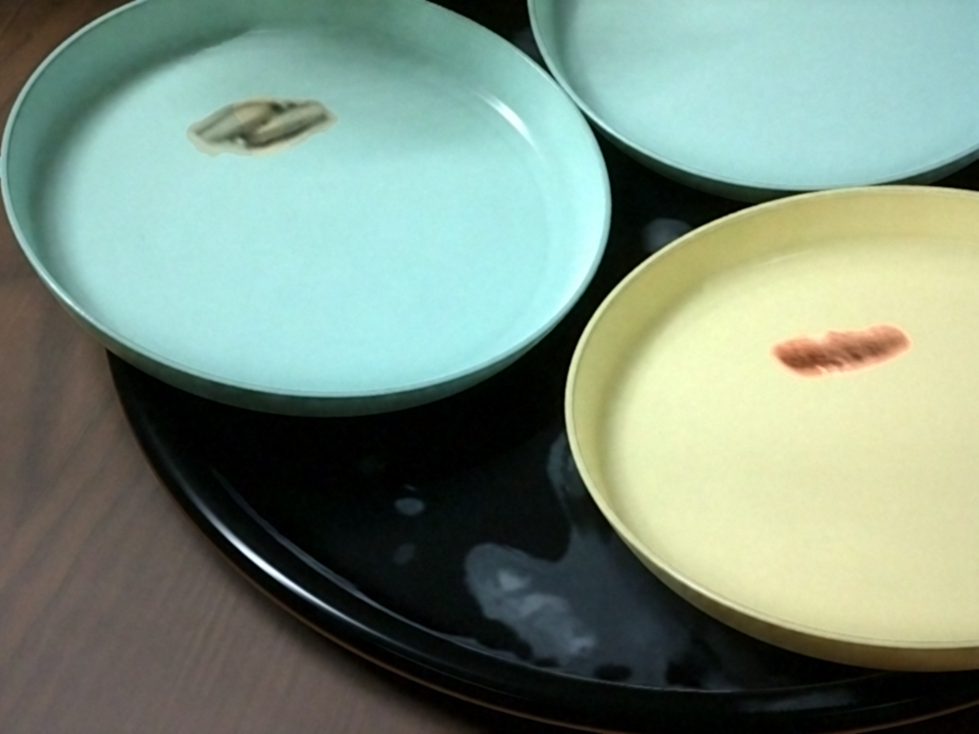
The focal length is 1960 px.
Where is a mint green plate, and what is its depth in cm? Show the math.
Position in the image: (319, 140)
Opposite edges: (5, 208), (610, 208)
Apparent size = 610 − 5 = 605 px
Real size ≈ 18.4 cm
Distance from the camera = focal length × real size ÷ apparent size = 1960 × 18.4 ÷ 605 = 59.6 cm
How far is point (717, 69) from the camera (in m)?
0.660
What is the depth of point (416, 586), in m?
0.530
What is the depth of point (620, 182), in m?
0.637
